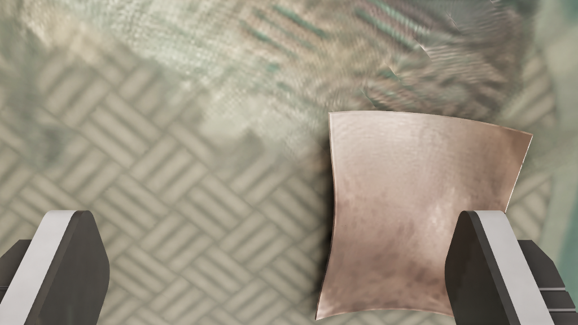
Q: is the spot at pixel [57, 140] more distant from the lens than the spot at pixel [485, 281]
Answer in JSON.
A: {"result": true}
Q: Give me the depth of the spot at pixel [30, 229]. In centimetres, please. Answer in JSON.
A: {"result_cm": 15.2}
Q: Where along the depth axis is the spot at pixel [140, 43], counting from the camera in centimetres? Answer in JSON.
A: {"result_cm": 12.8}
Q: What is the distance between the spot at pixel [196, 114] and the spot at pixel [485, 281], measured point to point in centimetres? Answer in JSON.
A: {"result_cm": 8.2}
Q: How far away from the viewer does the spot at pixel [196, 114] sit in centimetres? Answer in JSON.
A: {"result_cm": 13.7}
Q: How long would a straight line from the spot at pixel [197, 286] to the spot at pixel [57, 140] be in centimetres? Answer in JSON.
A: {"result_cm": 5.9}
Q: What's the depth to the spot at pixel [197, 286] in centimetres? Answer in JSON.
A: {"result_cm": 16.1}
